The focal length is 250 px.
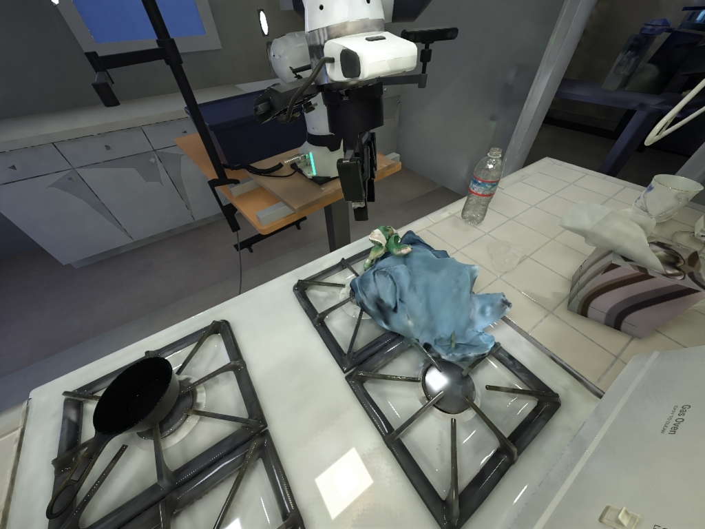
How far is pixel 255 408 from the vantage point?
0.396 metres

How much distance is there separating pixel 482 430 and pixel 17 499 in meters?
0.640

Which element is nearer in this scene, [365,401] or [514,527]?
[514,527]

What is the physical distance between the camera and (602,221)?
15.69 inches

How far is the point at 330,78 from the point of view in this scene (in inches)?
10.84

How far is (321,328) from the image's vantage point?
49.0 centimetres

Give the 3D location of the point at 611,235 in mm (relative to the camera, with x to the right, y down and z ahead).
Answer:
(409, -46, 401)

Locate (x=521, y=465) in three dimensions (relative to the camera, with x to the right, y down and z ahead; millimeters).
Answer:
(231, 275, 347)

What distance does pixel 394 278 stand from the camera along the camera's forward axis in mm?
460

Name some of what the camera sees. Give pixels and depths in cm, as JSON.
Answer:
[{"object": "striped box", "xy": [615, 282], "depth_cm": 42.0}, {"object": "small black pan", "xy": [149, 391], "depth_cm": 39.3}, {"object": "blue cloth", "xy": [403, 293], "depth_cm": 45.3}, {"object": "clear plastic bottle", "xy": [472, 210], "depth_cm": 66.3}, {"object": "burner grate", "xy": [68, 434], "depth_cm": 37.7}]

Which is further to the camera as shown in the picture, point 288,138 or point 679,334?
point 288,138

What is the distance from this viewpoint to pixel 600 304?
45.5cm

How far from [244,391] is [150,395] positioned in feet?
0.442

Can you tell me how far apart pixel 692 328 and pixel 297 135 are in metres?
1.425

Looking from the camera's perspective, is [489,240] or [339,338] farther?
[489,240]

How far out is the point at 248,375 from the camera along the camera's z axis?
0.435 meters

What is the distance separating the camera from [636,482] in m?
0.192

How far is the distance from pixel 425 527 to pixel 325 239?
1.919 metres
